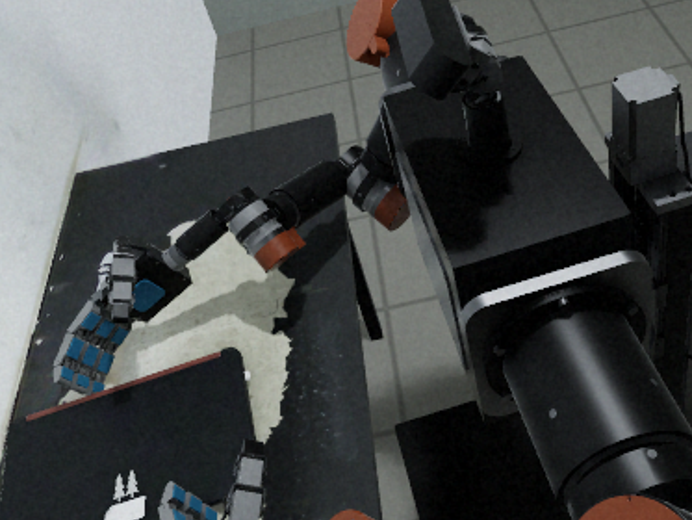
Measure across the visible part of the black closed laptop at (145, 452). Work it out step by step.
Physical span ≈ 39.9 cm
Opposite edges: (0, 501), (252, 417)
Span in pixels = √((252 − 0)² + (501 − 417)²) = 266 px
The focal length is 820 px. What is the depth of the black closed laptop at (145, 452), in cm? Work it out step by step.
Depth = focal length × physical span / span in pixels = 820 × 39.9 / 266 = 123.0 cm
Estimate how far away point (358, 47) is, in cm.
126.4
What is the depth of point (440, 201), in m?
0.847
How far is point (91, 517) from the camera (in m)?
1.183
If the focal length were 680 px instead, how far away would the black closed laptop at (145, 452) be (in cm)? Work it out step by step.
Depth = focal length × physical span / span in pixels = 680 × 39.9 / 266 = 102.0 cm
